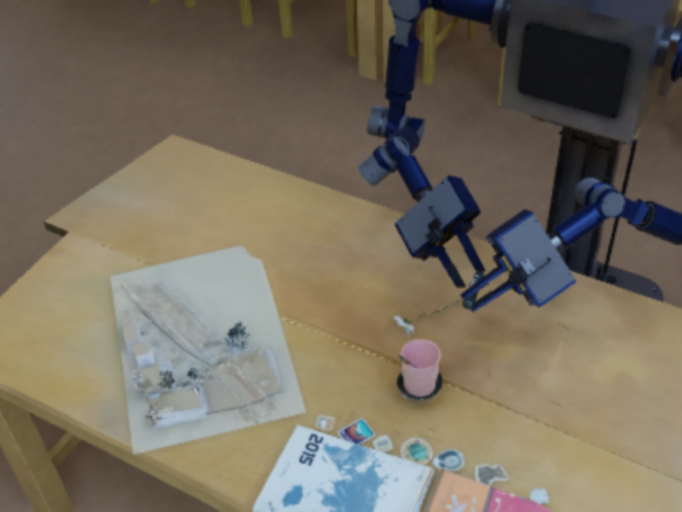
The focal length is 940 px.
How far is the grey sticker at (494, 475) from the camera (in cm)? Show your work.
True size ≈ 6.0 cm
Edges: (475, 475), (507, 475)
Size in pixels = 507 − 475 = 32 px
Depth = focal length × true size ÷ size in pixels = 940 × 6.0 ÷ 32 = 176.2 cm
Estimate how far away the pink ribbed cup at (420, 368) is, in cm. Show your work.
True size ≈ 11.6 cm
Edges: (420, 339), (420, 396)
Size in pixels = 396 − 339 = 57 px
Depth = focal length × true size ÷ size in pixels = 940 × 11.6 ÷ 57 = 191.3 cm
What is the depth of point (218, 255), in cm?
223.2
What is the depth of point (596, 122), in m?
1.876
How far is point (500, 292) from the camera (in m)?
1.664
